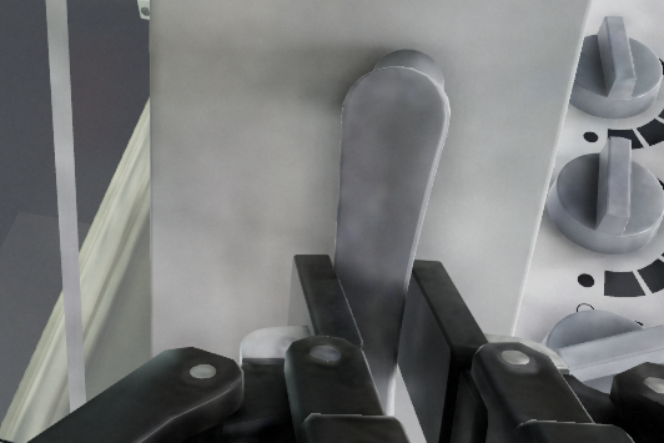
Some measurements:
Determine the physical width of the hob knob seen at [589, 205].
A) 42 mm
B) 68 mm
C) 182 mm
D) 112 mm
A
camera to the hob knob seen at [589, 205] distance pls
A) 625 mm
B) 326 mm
B
